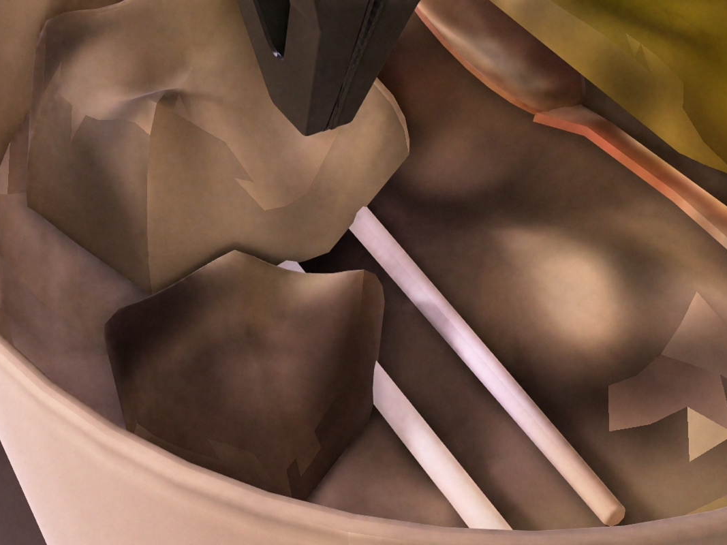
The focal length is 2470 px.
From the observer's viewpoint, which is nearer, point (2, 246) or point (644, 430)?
point (644, 430)

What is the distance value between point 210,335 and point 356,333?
2.5 centimetres

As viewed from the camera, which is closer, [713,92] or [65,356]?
[65,356]

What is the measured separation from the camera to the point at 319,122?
0.42m

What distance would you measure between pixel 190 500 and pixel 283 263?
0.281 feet

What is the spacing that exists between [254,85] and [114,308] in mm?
48

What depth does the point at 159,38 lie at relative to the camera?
457 mm

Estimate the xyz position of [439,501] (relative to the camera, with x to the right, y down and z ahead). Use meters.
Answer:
(0.013, 0.038, 0.414)

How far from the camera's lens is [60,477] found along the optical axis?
1.322 feet

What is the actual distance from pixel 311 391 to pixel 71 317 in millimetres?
54

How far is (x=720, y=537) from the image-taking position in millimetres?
366

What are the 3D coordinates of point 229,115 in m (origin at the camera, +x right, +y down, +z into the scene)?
(-0.024, -0.028, 0.447)

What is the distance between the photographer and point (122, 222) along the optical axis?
0.44 metres

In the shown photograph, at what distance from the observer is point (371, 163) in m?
0.46

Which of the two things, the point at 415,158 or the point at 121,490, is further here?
the point at 415,158

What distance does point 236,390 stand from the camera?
0.42 meters

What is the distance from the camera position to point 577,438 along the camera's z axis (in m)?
0.42
